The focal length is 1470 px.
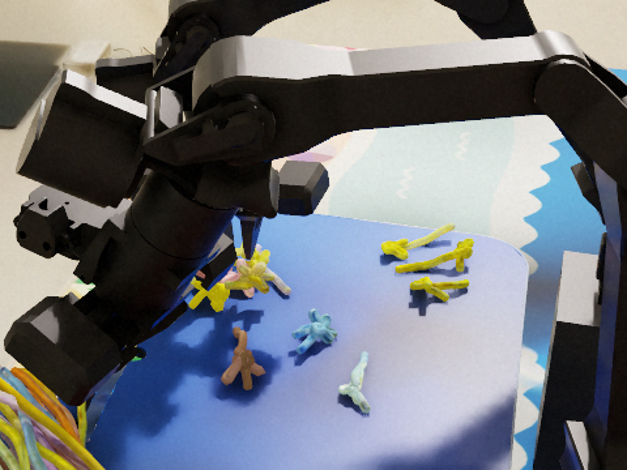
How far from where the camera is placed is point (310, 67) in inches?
33.14

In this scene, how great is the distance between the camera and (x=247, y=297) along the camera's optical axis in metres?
1.442

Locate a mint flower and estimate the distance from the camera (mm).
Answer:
(342,389), 1302 mm

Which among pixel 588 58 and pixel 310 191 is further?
pixel 310 191

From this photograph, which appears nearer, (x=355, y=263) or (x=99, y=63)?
(x=99, y=63)

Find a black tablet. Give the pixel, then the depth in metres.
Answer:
(16,77), 2.524 metres

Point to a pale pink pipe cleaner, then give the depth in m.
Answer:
(1, 397), 1.197 m

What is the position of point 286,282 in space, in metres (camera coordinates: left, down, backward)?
(0.027, 0.048, -1.469)

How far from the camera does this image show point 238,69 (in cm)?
82.8

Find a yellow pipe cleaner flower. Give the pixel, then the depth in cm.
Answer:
[218,290], 141.4 cm

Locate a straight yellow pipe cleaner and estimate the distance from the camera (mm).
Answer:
(82,452), 1138 mm

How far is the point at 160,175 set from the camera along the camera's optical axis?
864 mm

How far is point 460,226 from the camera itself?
2.058 m

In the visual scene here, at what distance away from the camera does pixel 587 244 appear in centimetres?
201.0

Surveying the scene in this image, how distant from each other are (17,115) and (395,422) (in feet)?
4.228

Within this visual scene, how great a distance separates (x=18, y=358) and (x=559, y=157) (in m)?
1.482

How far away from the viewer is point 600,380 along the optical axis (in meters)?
0.992

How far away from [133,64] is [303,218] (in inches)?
13.11

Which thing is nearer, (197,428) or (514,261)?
(197,428)

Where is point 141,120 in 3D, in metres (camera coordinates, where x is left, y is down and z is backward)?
(0.099, -0.066, -0.852)

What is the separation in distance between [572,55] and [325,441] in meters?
0.513

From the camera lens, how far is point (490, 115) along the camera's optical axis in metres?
0.856
